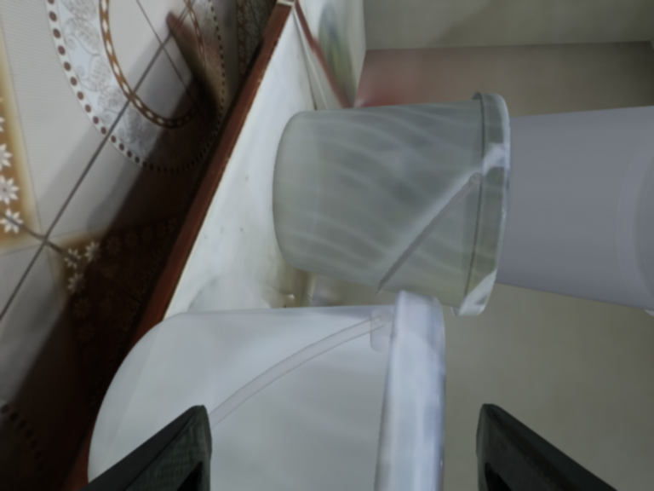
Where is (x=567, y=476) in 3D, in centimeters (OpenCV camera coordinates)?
(3.9, 3.7, 6.2)

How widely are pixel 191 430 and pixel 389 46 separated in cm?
98.8

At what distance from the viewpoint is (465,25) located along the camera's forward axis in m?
0.839

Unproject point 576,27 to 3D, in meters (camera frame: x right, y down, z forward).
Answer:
(0.519, -0.453, 0.803)

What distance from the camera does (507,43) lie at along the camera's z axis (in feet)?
2.804

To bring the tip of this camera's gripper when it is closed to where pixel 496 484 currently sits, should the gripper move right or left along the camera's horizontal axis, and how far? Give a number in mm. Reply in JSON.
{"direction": "right", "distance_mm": 34}

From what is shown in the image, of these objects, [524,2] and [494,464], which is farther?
[524,2]

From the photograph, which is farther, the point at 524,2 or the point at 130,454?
the point at 524,2

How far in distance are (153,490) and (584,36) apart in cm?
106.0

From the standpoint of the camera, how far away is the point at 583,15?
2.565ft

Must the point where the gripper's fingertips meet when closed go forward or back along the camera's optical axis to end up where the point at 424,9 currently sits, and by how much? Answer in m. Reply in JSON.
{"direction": "forward", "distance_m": 0.734}

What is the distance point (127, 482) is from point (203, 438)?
0.029m

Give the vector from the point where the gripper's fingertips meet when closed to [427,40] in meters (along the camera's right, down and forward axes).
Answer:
(0.228, -0.513, 0.789)

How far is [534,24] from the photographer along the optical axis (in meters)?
0.812

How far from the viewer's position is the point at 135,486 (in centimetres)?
6.1

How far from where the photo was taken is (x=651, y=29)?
0.781m

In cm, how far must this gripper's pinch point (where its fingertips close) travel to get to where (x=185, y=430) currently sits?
3.5

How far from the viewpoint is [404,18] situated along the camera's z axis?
0.850m

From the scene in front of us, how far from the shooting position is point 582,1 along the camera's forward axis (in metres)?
0.760

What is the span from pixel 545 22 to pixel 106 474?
3.355 feet

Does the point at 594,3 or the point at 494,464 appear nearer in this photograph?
the point at 494,464

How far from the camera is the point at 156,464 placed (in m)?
0.067

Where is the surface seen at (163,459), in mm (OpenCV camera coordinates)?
(-29, 39, 70)
